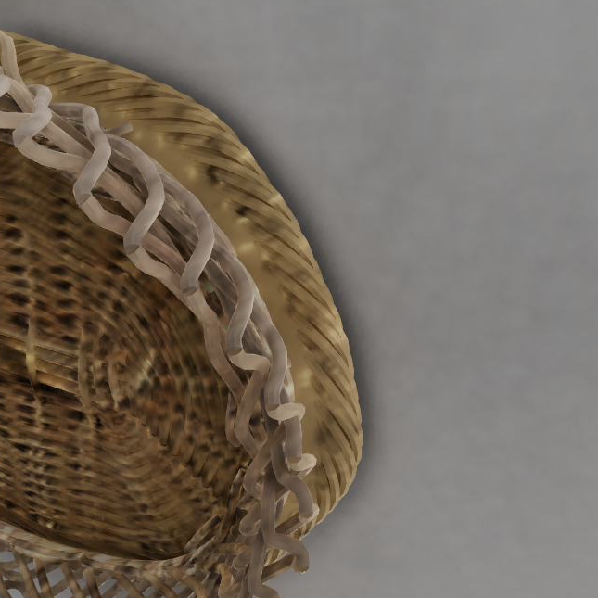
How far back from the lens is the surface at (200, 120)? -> 20.3cm
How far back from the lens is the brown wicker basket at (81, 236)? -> 23.5cm
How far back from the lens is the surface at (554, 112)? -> 17.6cm
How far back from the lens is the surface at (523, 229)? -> 18.9cm
